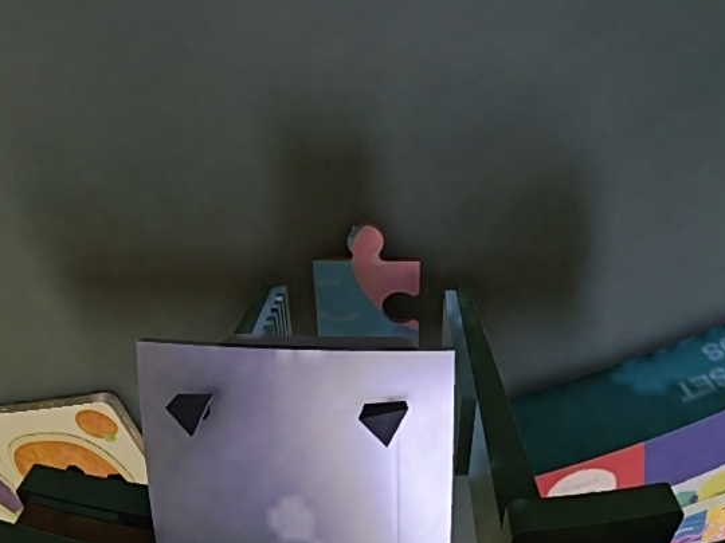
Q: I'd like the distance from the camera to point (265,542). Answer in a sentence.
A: Point (265,542) sits about 45 mm away.
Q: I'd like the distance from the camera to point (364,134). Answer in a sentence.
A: Point (364,134) sits about 141 mm away.
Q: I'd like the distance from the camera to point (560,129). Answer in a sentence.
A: Point (560,129) sits about 136 mm away.
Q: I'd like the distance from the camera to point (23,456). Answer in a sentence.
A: Point (23,456) sits about 202 mm away.
